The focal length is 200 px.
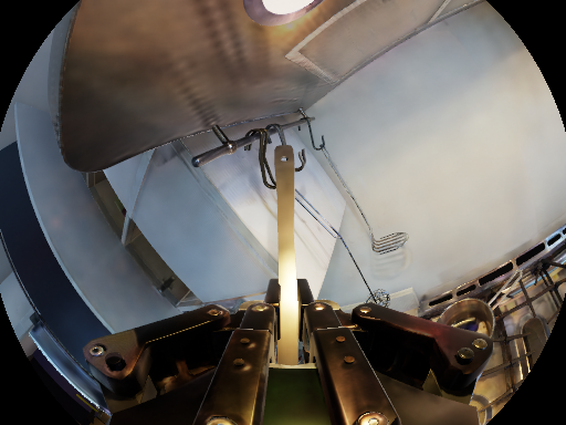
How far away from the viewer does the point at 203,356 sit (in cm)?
6.7

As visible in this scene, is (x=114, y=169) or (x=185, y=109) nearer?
(x=185, y=109)

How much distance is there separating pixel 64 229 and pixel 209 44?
0.658m

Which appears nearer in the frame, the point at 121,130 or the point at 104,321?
the point at 121,130

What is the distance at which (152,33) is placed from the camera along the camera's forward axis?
0.043 meters

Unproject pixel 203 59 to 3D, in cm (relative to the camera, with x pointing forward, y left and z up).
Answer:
(8.1, 4.2, 8.2)

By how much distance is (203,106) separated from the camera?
0.429 feet

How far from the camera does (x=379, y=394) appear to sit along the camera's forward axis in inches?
1.00

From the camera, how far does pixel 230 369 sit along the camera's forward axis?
0.117ft

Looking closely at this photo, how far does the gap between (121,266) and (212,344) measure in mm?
679

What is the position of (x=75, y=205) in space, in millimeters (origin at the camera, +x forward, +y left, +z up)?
(420, 690, 24)

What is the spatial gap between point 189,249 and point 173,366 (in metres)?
0.317

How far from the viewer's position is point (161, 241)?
1.248 feet

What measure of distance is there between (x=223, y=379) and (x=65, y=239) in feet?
2.167

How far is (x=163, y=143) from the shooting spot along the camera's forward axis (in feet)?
0.432

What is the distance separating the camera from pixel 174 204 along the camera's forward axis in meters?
0.293

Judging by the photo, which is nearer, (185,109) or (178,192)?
(185,109)
